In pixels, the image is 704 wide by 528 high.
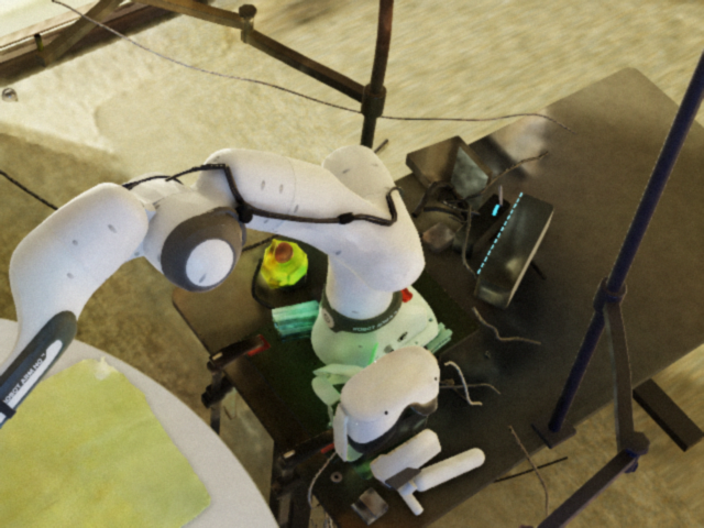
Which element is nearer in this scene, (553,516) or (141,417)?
(553,516)

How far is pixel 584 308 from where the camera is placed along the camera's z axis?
2251 mm

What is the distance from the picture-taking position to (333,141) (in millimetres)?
3469

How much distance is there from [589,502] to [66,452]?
900 mm

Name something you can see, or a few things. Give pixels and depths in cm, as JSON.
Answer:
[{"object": "headset", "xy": [387, 415], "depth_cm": 184.0}, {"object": "controller", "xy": [399, 472], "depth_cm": 195.7}, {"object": "computer", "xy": [491, 287], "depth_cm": 220.3}, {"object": "stop button", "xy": [288, 265], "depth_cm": 217.9}]

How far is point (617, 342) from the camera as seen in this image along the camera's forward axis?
5.624ft

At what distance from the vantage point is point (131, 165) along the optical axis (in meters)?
3.35

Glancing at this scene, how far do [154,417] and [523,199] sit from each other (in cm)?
80.6

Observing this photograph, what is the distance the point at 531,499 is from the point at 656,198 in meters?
1.40

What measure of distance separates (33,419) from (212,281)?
0.61 meters

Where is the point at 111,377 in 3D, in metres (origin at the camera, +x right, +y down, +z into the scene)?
(-0.414, 0.196, 2.096)

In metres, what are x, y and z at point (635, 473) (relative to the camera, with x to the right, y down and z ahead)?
(0.673, 0.498, 2.892)

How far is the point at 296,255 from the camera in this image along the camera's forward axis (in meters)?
2.19

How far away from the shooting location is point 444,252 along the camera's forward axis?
90.76 inches

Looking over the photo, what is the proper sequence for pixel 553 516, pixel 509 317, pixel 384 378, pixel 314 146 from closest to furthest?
pixel 553 516, pixel 384 378, pixel 509 317, pixel 314 146

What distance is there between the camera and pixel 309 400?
2.07m

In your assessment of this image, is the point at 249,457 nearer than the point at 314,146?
Yes

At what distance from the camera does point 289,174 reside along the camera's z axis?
1.67 m
